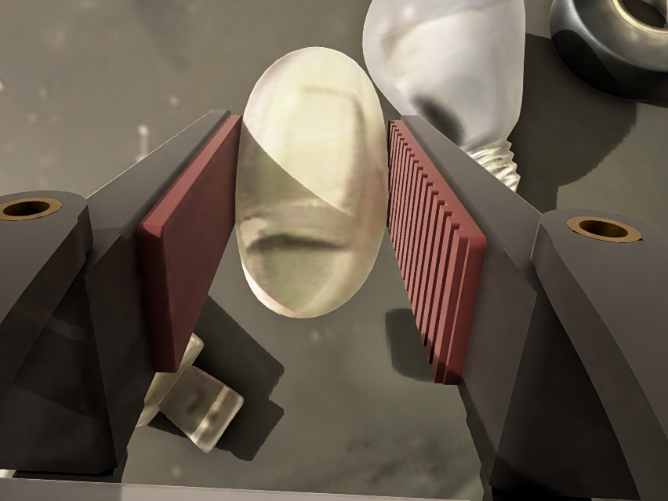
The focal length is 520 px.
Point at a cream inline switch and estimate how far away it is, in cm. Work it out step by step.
Position in the image: (337, 145)
Edge pixels: (312, 47), (312, 317)
Size in the image = 317 − 47 = 270 px
Physical size ≈ 6.1 cm
Depth = focal length × physical size / size in the image = 520 × 6.1 / 270 = 11.7 cm
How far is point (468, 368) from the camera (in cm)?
6.4
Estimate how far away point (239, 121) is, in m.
0.12
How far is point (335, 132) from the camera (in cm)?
10.9
